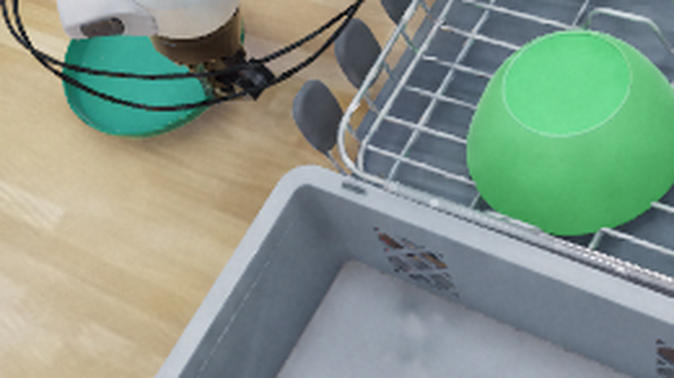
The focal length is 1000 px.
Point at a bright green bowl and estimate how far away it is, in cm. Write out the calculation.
Position in the image: (561, 107)
Opposite edges: (485, 89), (673, 183)
Apparent size = sqrt((673 - 485)**2 + (183 - 89)**2) = 210 px
True size ~ 14.4 cm
Depth = focal length * true size / apparent size = 1000 * 14.4 / 210 = 68.6 cm
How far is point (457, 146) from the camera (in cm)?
78.5
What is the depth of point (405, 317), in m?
0.758
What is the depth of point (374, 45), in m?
0.749
